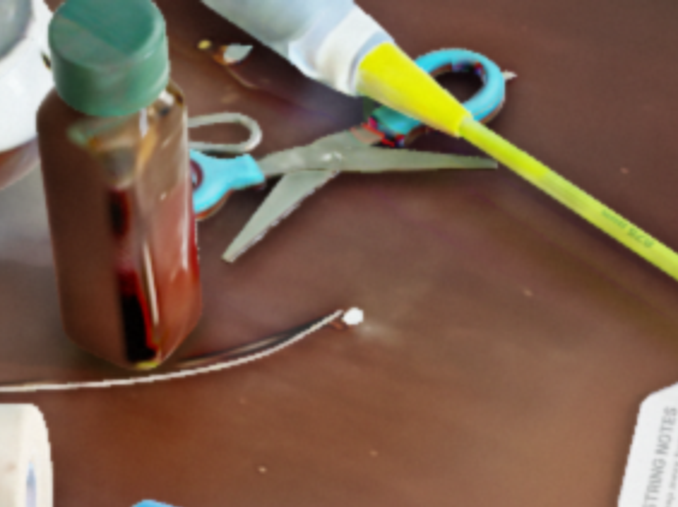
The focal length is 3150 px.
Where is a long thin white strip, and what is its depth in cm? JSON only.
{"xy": [352, 313], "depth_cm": 102.4}
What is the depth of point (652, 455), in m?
0.99
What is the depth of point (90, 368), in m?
1.02
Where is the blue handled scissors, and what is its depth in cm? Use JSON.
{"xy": [207, 171], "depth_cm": 106.2}
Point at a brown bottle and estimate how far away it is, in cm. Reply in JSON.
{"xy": [116, 303], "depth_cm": 99.1}
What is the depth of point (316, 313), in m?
1.03
